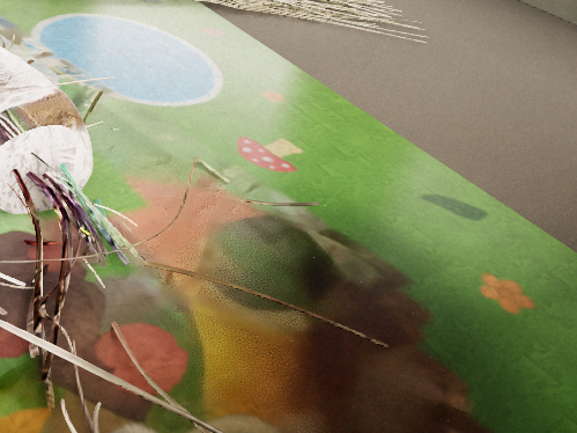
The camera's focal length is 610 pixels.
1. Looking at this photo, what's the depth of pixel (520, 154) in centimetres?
It's about 101.2 cm away.
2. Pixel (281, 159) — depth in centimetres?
Depth: 77.3 cm.
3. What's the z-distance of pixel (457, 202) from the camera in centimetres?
Approximately 80.3 cm.
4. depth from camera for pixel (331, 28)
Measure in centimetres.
Its depth is about 131.8 cm.
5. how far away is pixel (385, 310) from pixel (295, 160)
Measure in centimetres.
They're about 26.7 cm apart.
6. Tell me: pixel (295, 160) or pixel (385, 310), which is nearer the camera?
It's pixel (385, 310).
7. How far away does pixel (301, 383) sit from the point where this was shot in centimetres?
It's roughly 48.0 cm from the lens.
